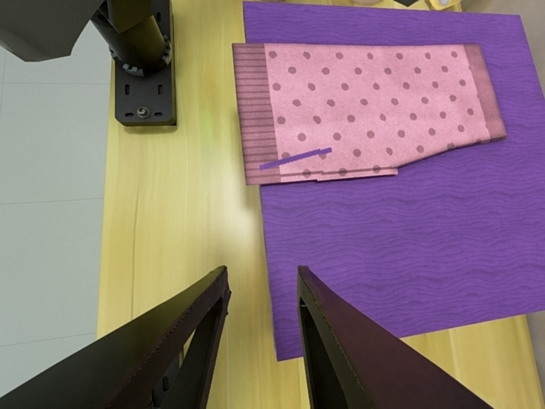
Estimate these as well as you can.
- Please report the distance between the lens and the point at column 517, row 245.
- 21 centimetres.
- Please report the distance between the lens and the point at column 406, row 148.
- 20 centimetres.
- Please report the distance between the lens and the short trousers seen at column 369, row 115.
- 20 centimetres.
